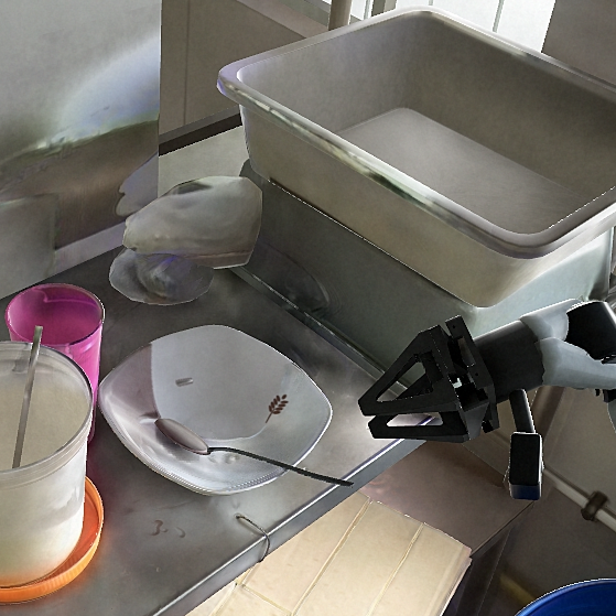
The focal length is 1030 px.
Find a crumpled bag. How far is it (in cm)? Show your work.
Location: (203, 208)
Endpoints: (115, 288), (262, 192)
Apparent size = √((262 - 115)² + (288 - 192)²) = 176 px
Actual size ≈ 18.7 cm
Distance from the camera = focal length · actual size / apparent size = 1030 · 18.7 / 176 = 109.4 cm
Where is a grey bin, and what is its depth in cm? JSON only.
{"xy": [461, 142], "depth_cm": 124.0}
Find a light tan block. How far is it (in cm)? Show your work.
Location: (421, 575)
Endpoints: (392, 578), (443, 608)
Apparent size = √((443 - 392)² + (608 - 578)²) = 59 px
Actual size ≈ 7.7 cm
Distance from the camera = focal length · actual size / apparent size = 1030 · 7.7 / 59 = 134.4 cm
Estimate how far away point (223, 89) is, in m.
1.070
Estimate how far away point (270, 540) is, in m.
0.929
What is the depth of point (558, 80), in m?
1.174
